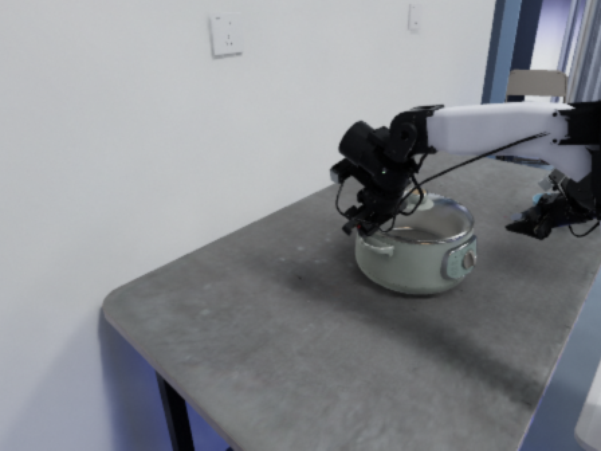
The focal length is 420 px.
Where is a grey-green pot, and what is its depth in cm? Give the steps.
Position in the image: (417, 269)
Endpoints: (358, 264), (476, 259)
Size in pixels = √((476 − 358)² + (264 − 259)²) = 118 px
Actual size ≈ 23.6 cm
Distance from the camera = focal length × actual size ÷ size in pixels = 420 × 23.6 ÷ 118 = 84.0 cm
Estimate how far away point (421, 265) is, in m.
0.815
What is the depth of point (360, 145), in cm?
63.6
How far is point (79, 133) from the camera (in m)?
0.782
